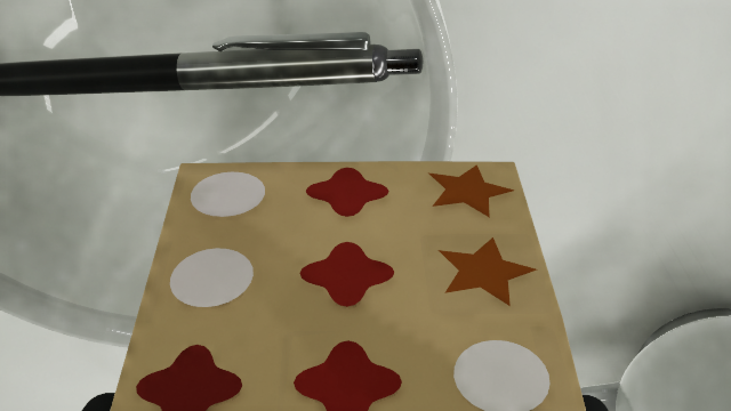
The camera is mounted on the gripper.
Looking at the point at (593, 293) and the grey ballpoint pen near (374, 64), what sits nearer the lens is the grey ballpoint pen near (374, 64).
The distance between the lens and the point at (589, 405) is 12.0 centimeters.
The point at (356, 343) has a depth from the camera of 9.9 centimeters.
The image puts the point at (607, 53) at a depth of 26.0 centimeters.
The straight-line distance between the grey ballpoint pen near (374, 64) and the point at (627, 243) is 16.6 centimeters.
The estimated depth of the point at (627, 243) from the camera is 31.0 centimeters.
